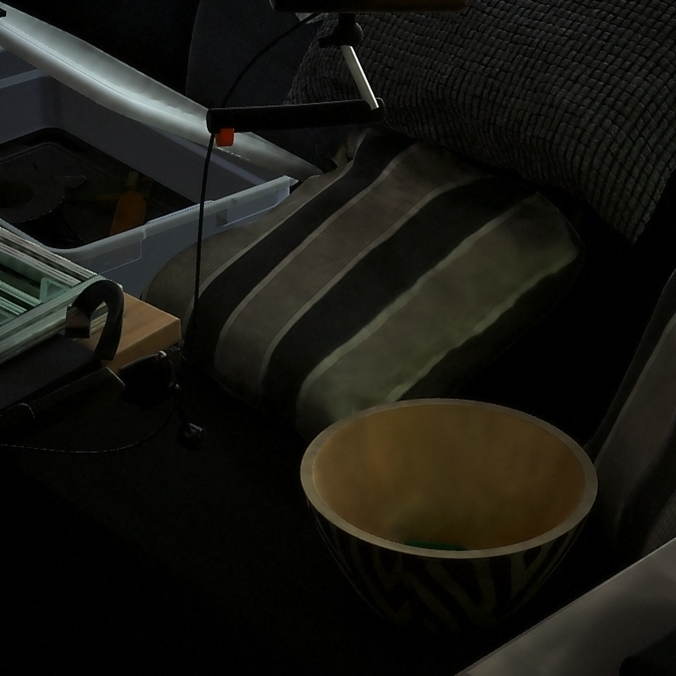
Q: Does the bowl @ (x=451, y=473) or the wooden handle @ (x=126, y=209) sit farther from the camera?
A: the wooden handle
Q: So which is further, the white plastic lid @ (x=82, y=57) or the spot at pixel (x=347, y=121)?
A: the white plastic lid @ (x=82, y=57)
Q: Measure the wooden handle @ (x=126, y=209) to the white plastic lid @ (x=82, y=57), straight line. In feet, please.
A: 0.7 ft
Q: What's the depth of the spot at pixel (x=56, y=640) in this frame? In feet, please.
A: 10.8 ft
